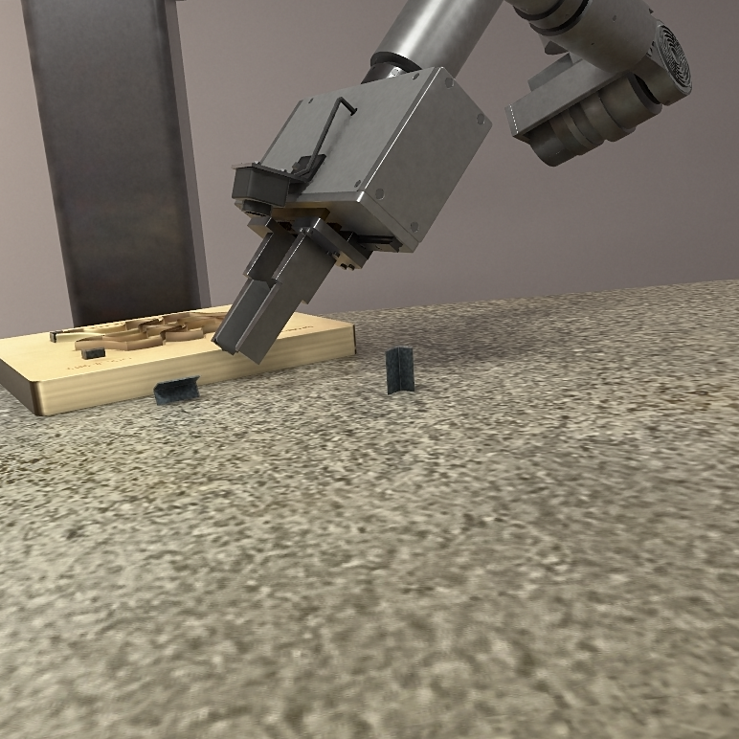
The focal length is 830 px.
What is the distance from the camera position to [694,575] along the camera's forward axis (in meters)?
0.231

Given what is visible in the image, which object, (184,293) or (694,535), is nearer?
(694,535)

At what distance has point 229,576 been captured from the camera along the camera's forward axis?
9.70 inches

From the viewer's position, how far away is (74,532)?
0.286 m

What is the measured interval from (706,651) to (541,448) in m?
0.153

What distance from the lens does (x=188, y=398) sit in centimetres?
45.8

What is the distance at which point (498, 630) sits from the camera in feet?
0.684

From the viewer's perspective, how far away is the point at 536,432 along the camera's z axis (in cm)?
36.5

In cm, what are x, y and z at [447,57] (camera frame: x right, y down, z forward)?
(4.4, -17.7, 48.5)

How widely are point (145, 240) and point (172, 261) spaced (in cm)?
3.6

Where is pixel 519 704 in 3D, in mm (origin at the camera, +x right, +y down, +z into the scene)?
(33, 73, 179)

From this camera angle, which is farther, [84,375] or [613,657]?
[84,375]

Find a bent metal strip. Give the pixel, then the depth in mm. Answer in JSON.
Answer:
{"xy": [167, 393], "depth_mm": 454}

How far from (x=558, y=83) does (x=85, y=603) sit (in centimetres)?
69.3

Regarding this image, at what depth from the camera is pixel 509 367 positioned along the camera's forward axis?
1.603ft

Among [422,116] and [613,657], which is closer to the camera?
[613,657]

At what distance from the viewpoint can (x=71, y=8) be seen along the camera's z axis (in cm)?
83.5

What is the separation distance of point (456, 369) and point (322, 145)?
14.9 centimetres
